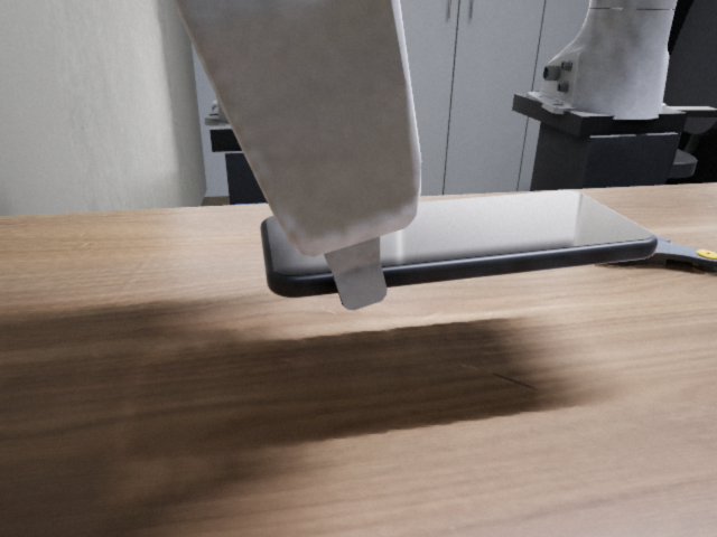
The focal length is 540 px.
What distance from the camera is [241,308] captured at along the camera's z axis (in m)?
0.328

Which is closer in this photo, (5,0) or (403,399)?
(403,399)

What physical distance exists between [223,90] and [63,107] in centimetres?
121.3

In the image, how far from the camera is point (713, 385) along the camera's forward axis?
0.267 m

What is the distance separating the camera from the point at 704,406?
0.830 ft

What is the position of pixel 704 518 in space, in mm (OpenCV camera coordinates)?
(126, 91, 198)

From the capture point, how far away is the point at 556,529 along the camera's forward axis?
193mm

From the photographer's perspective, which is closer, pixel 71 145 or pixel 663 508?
pixel 663 508

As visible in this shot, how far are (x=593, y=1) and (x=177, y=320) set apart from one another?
736mm

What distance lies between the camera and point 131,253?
396 millimetres

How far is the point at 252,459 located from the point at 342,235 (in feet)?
0.414

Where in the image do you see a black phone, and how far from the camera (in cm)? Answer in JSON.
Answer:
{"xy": [480, 229], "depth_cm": 25.3}

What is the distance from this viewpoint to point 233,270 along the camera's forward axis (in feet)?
1.226

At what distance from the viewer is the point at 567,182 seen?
824mm

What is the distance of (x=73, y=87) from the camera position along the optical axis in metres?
1.196

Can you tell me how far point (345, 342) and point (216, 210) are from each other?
23.4 cm

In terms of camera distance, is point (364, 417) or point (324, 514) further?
point (364, 417)

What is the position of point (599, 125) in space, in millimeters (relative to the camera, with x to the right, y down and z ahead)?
(339, -201, 762)
